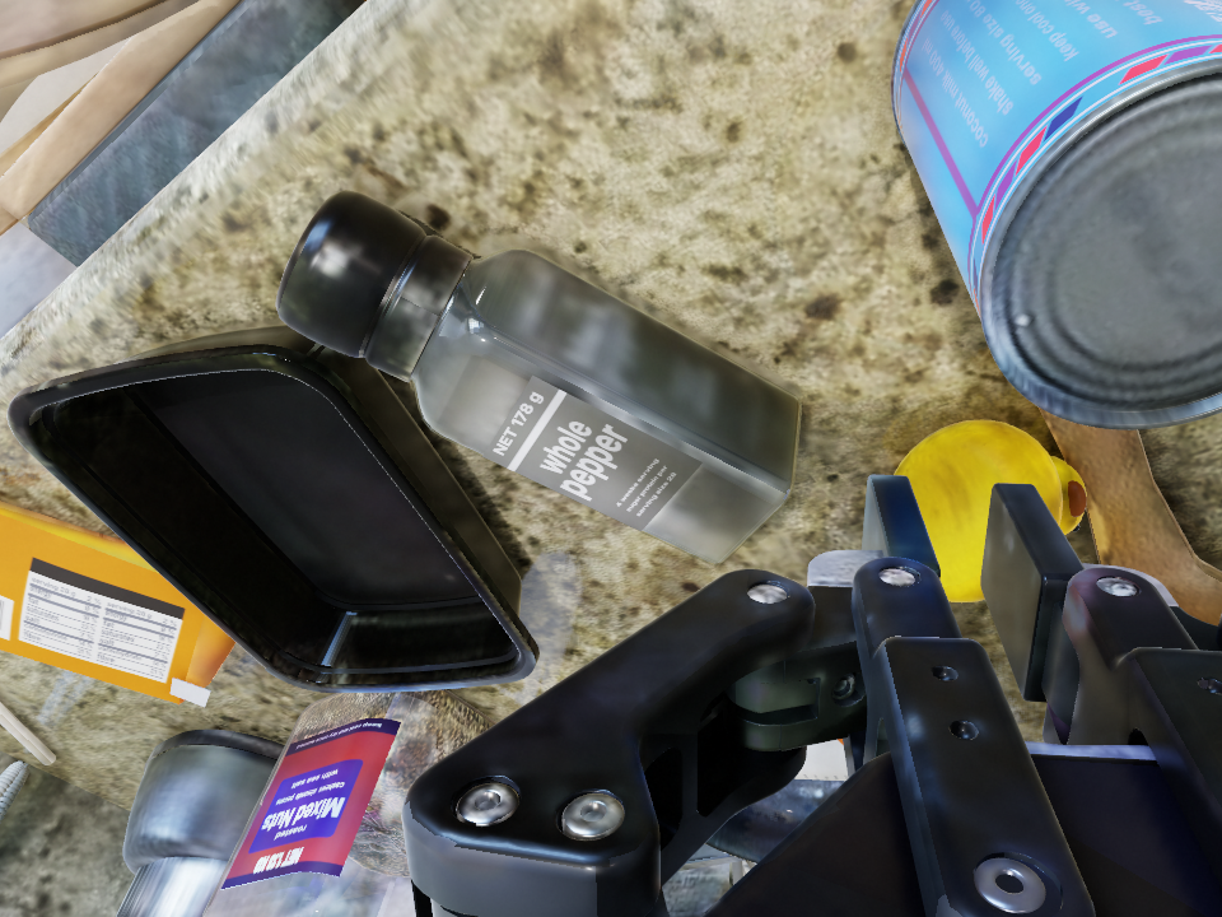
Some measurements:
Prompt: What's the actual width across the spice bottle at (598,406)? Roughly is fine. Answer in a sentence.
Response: The estimated width of the spice bottle at (598,406) is 7 centimetres.

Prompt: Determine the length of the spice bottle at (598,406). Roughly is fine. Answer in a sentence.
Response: The true length of the spice bottle at (598,406), not its pixel size, is 13 centimetres.

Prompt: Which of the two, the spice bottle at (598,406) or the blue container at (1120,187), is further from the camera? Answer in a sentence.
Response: Of the spice bottle at (598,406) and the blue container at (1120,187), the one farther from the camera is the spice bottle.

